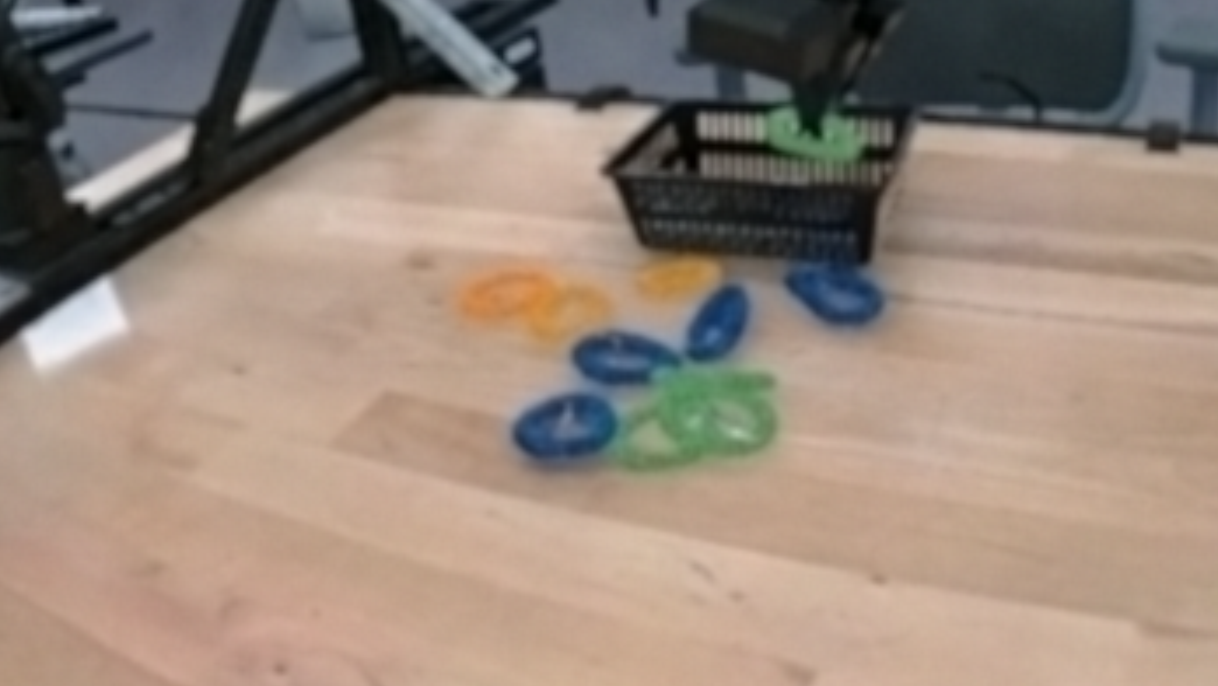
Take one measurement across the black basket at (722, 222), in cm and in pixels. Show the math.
Real size ≈ 16.3 cm
Edges: (602, 175), (906, 185)
Size in pixels = √((906 − 602)² + (185 − 175)²) = 304 px
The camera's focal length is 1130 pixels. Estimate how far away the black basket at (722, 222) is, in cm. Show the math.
Distance = focal length × real size ÷ size in pixels = 1130 × 16.3 ÷ 304 = 60.6 cm
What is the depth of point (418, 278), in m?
0.63
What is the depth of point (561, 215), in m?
0.68
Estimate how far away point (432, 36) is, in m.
0.90
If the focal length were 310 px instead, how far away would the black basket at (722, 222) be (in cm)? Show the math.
Distance = focal length × real size ÷ size in pixels = 310 × 16.3 ÷ 304 = 16.6 cm
